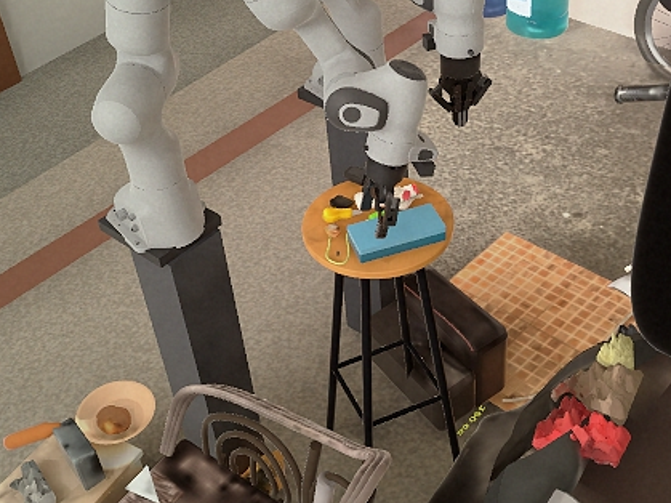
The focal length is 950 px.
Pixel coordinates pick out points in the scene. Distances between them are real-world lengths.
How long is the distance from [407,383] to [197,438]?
565mm

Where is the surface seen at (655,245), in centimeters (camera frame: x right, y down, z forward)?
(53.2, -1.0, 160.3)

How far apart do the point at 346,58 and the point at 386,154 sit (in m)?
0.19

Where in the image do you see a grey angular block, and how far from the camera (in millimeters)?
(90,478), 2177 millimeters

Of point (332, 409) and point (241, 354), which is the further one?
point (332, 409)

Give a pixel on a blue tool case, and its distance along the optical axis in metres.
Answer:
(410,233), 1.865 metres

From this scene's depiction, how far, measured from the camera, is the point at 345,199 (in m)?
2.00

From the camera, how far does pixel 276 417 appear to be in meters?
1.81

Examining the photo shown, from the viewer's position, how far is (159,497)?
1.99 metres

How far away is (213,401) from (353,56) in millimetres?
910

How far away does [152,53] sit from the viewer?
164.5 centimetres

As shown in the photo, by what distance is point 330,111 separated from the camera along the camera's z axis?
165.8 centimetres

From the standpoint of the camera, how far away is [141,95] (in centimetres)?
166.4

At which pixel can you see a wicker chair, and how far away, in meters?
(188, 478), 2.026 meters

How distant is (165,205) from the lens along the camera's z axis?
1857 mm

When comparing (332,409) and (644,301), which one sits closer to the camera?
(644,301)

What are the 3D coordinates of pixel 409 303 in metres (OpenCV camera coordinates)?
(0.200, 0.142, 2.606)

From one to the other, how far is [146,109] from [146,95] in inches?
1.06

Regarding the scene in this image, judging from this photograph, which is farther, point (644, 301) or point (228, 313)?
point (228, 313)

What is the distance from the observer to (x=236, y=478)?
2.02m
